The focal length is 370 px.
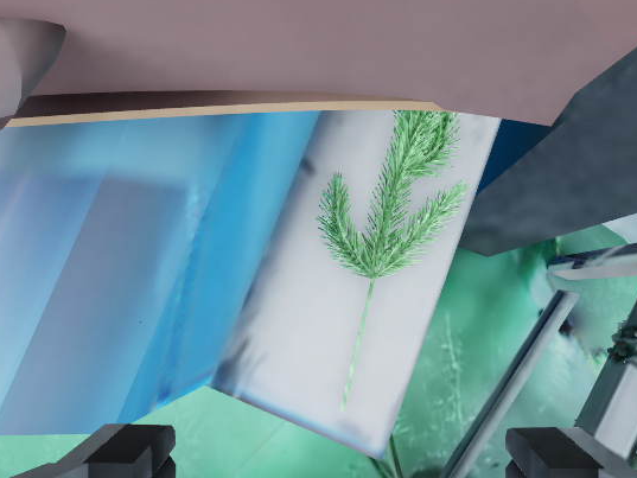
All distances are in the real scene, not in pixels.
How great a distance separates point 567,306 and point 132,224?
77.4 centimetres

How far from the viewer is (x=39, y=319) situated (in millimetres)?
148

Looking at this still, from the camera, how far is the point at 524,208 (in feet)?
1.582

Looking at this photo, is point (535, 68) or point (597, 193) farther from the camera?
point (597, 193)

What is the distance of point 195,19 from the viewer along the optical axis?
0.088 meters

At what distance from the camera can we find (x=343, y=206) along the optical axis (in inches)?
10.32

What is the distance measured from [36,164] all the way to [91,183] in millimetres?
27

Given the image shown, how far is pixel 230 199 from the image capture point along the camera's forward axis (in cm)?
19.8

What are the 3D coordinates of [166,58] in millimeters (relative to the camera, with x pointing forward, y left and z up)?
(104, 42, 50)

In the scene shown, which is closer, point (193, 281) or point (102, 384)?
point (102, 384)

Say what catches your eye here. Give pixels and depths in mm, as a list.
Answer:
- green pine sprig [416, 161]: 257 mm

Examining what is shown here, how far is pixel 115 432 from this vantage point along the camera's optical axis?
7.9cm

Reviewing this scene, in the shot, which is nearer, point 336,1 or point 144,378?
point 336,1

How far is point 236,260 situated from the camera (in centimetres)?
23.3

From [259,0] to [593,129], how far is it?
0.307 m

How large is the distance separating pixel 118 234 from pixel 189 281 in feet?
0.138

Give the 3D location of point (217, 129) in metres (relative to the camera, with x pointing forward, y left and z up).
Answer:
(0.176, 0.047, 0.051)

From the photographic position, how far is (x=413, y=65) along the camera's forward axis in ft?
0.317
